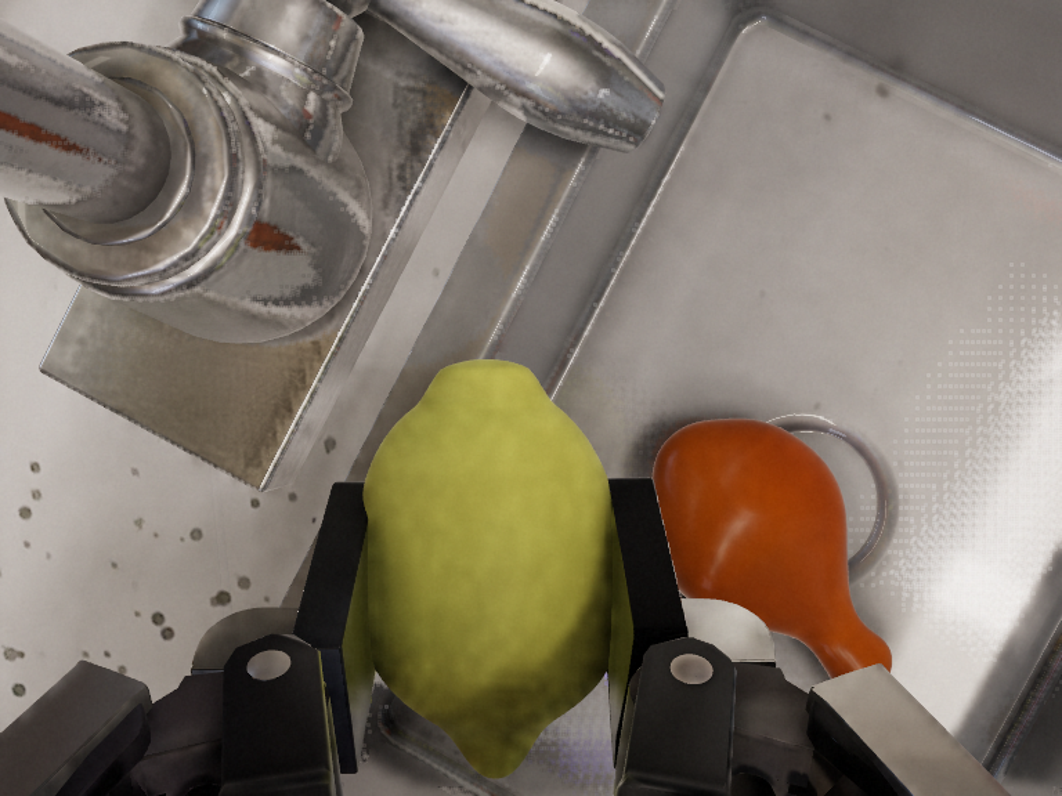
To fit around the yellow lemon, the fingers should spread three centimetres.
Along its longest axis, the yellow lemon measures six centimetres.
